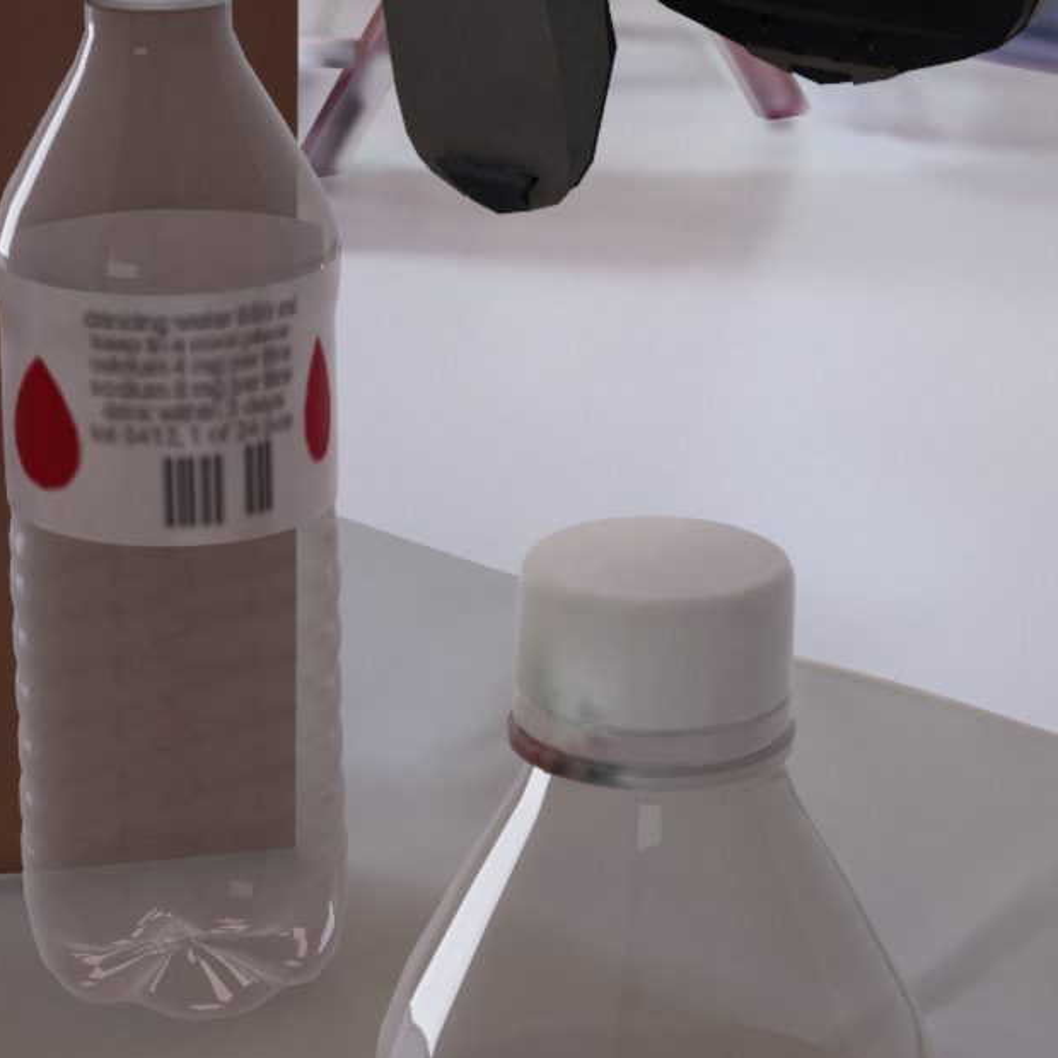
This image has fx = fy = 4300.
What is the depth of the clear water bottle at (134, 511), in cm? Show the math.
Real size ≈ 6.5 cm
Endpoints: (12, 513), (336, 509)
Size in the image = sqrt((336 - 12)^2 + (513 - 509)^2) = 324 px
Depth = focal length * real size / size in the image = 4300 * 6.5 / 324 = 86.3 cm
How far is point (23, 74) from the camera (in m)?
0.890
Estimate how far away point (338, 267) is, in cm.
84.7
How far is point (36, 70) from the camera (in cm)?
89.0
